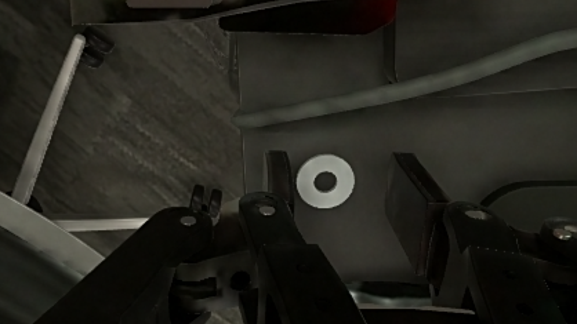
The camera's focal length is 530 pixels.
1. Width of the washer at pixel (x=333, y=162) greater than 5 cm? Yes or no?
No
